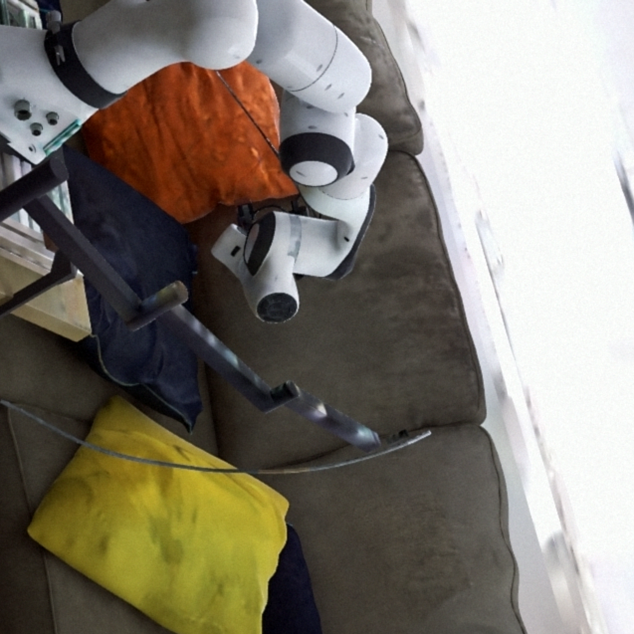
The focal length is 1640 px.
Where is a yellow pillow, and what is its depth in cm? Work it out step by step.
Pixel: (151, 550)
Edge pixels: (61, 472), (267, 583)
Apparent span = sqrt((267 - 61)^2 + (583 - 472)^2) = 234 px
True span: about 37.0 cm
Depth = focal length * true span / apparent span = 1640 * 37.0 / 234 = 259.3 cm
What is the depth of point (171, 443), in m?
2.666
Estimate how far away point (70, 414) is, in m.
2.679
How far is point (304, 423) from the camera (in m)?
2.936
